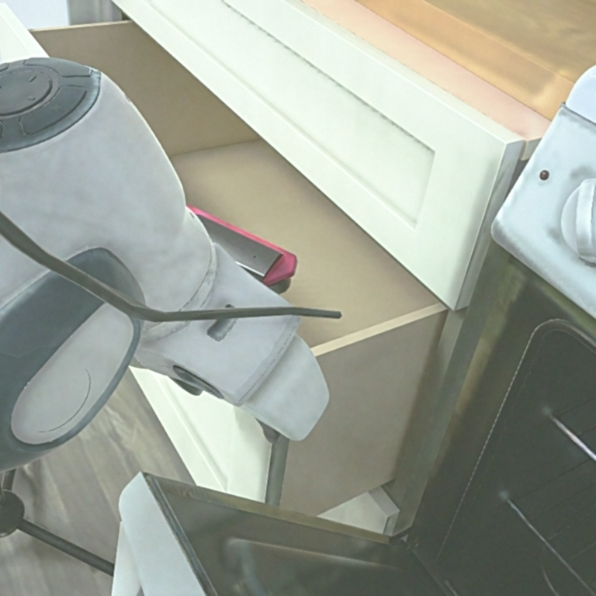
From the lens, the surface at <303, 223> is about 1195mm away.
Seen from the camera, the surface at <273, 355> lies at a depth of 389mm.
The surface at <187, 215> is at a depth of 373mm.
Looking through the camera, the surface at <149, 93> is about 1223mm away.
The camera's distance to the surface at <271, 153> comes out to 1371mm.
